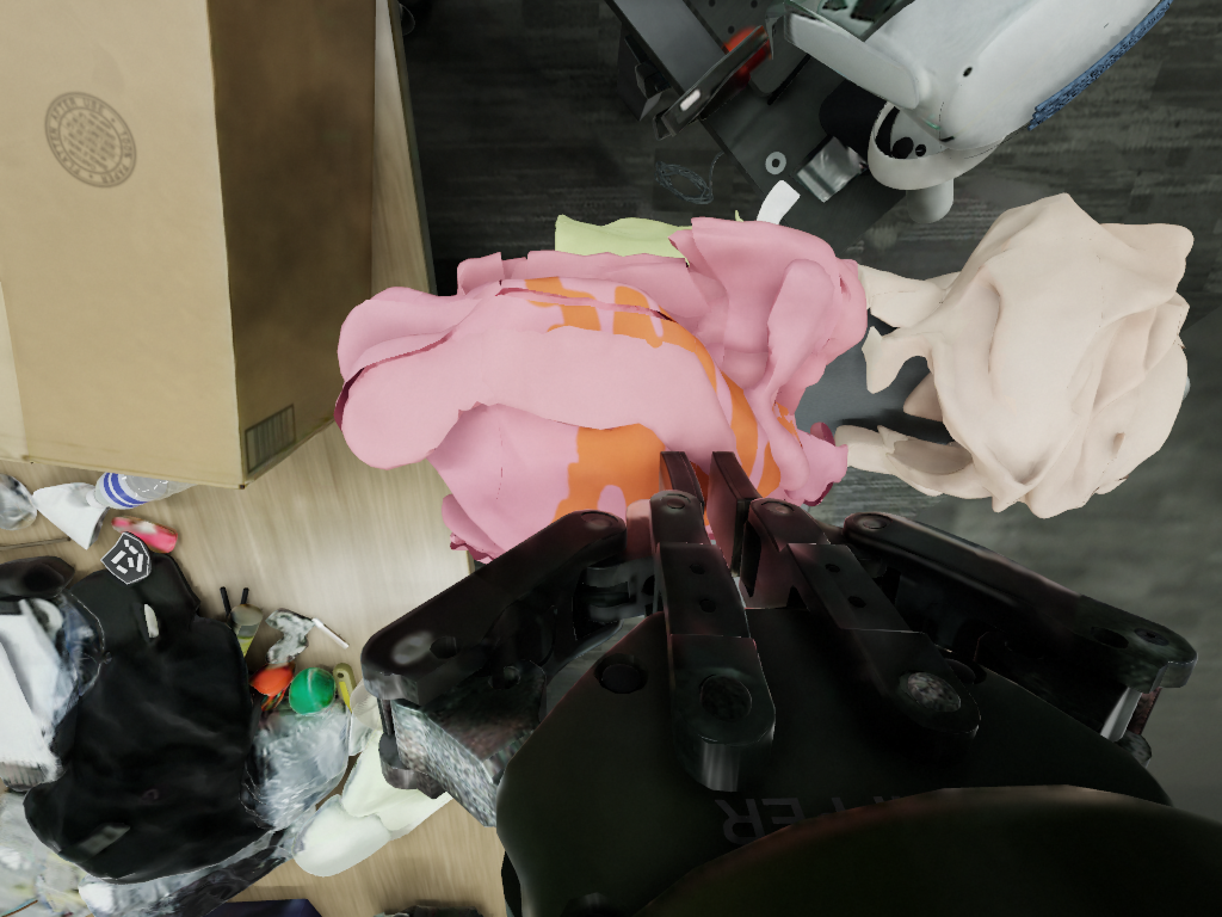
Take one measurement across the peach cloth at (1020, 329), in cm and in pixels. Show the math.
True size ≈ 16.0 cm
Edge pixels: (995, 512), (1039, 199)
Apparent size = sqrt((1039 - 995)^2 + (512 - 199)^2) = 316 px
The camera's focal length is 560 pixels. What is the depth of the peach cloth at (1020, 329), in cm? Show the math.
Depth = focal length * true size / apparent size = 560 * 16.0 / 316 = 28.4 cm
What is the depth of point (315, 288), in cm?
50.6
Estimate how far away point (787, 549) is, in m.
0.11
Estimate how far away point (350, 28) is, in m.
0.49
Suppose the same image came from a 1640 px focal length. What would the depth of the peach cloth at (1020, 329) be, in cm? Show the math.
Depth = focal length * true size / apparent size = 1640 * 16.0 / 316 = 83.0 cm
